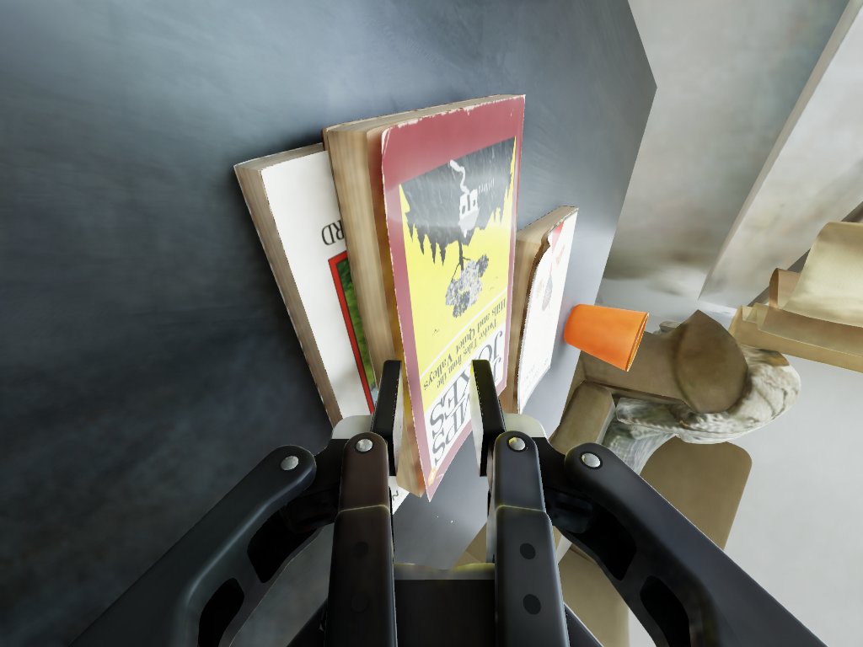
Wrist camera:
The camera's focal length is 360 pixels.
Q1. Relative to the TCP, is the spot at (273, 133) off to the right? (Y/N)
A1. N

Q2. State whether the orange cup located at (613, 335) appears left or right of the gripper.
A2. Right

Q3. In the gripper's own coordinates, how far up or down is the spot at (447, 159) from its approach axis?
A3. 7.8 cm up

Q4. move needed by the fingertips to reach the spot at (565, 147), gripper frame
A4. 10.5 cm to the right / 6.9 cm up / 20.8 cm forward

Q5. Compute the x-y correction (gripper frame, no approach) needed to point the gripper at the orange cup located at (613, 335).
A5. 21.6 cm to the right / 13.7 cm down

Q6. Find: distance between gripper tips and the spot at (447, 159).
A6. Around 8.2 cm

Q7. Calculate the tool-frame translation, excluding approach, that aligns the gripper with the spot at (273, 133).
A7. 4.9 cm to the left / 8.7 cm up

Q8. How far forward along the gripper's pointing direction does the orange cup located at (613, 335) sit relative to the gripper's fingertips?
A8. Around 24.9 cm

